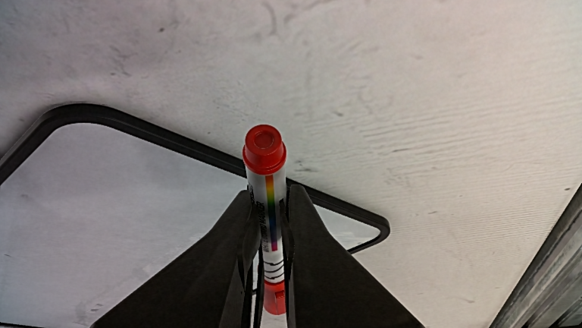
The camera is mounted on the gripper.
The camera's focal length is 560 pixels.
| camera-nearest of the point at [223, 12] and the point at [232, 270] | point at [232, 270] |
| distance from the point at [166, 323] to the point at [568, 259] (mm) | 376 |
| the point at [556, 68] depth value (mm) | 224 |
| shallower of the point at [65, 283] and the point at [489, 155] | point at [489, 155] |
| camera depth of the point at [166, 323] (mm) | 85 |
| the point at [223, 12] distance from the point at [232, 270] (mm) | 107 |
| the point at [568, 259] z distance from camera (mm) | 391 |
